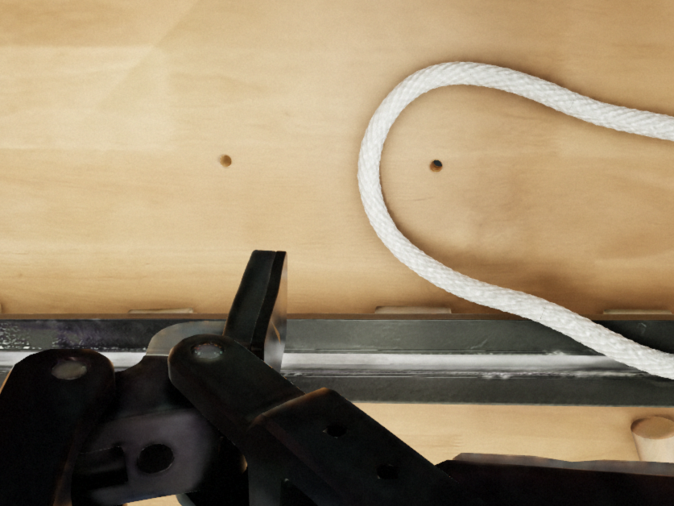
The white rope at (450, 282) is how far from the camera?
A) 544mm B) 889mm C) 2370mm D) 1452mm
A) 544mm

I'd like the distance from the camera to pixel (581, 186).
A) 1151mm B) 558mm C) 2375mm
B) 558mm

Judging from the image, how far is the white rope at (450, 282) from pixel (547, 294)?
A) 51mm B) 91mm C) 162mm
B) 91mm

Please give distance of pixel (581, 186) from pixel (174, 386).
A) 752mm B) 1146mm C) 493mm D) 1747mm
C) 493mm

How far away does pixel (21, 425) sit from the point where this was shot?
A) 54mm B) 95mm
B) 95mm

Let me know the depth of pixel (174, 386).
A) 113mm B) 227mm
A) 113mm

depth of pixel (274, 230)
A) 1671mm B) 2787mm C) 601mm D) 1002mm
C) 601mm

